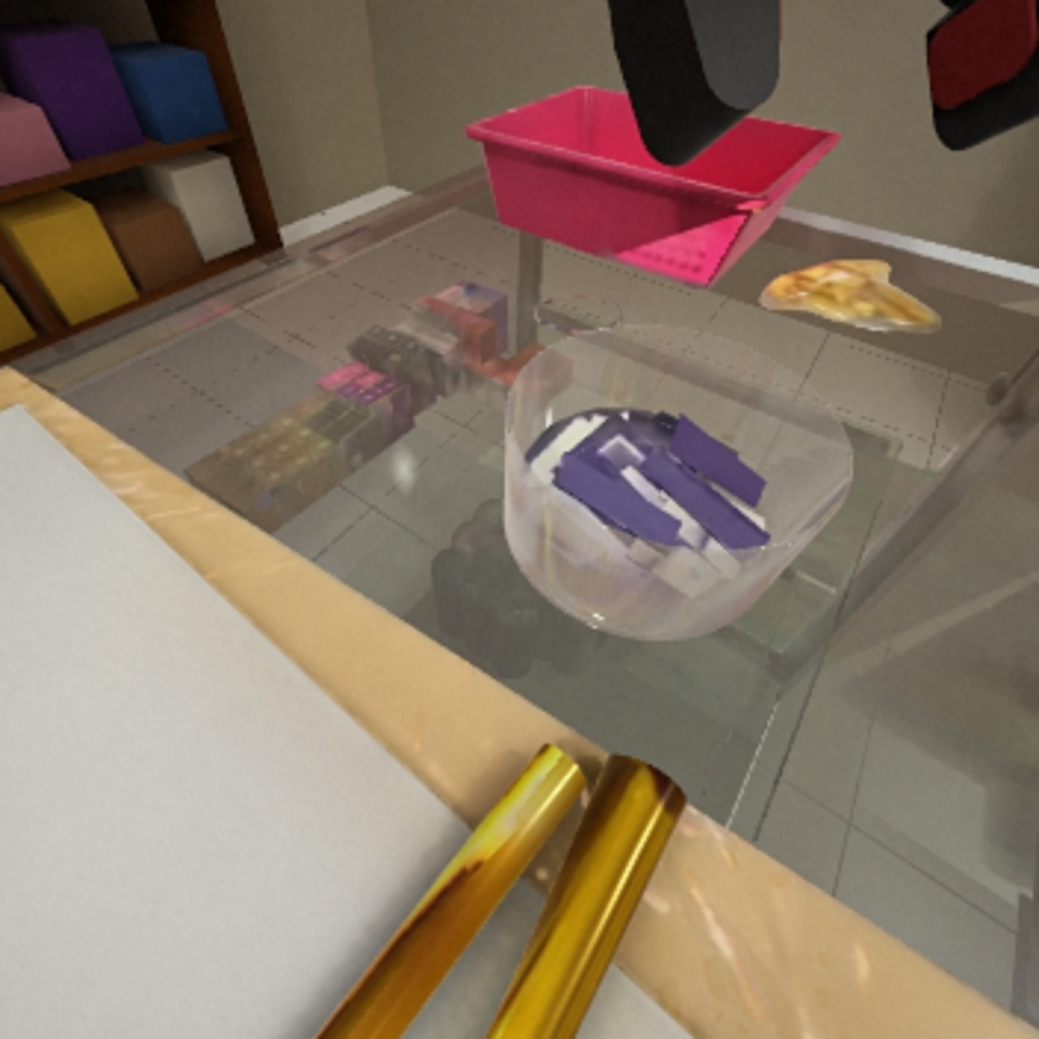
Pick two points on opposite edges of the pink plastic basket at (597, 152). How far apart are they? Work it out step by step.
Physical span ≈ 24.2 cm
Edges: (484, 158), (778, 212)
Span in pixels = sqrt((778 - 484)^2 + (212 - 158)^2) = 299 px
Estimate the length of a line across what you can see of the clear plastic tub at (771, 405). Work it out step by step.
Physical span ≈ 12.2 cm
Edges: (505, 482), (853, 482)
Span in pixels = 853 - 505 = 348 px
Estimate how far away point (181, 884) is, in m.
0.16
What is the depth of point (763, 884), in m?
0.17
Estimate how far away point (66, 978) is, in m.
0.15
